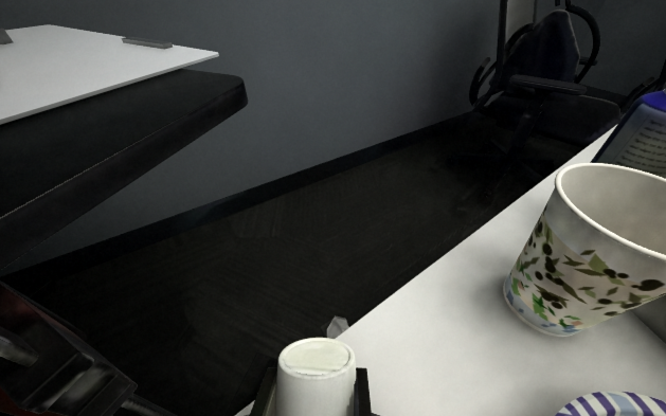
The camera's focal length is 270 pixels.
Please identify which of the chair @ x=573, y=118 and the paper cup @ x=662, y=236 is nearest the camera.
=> The paper cup
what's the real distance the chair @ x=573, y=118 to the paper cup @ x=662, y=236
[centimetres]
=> 124.8 cm
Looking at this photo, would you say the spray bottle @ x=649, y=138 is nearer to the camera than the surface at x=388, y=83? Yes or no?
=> Yes
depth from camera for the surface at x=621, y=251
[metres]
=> 0.132 m
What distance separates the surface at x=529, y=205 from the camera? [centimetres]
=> 31.5 cm
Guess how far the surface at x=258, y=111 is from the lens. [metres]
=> 1.113 m
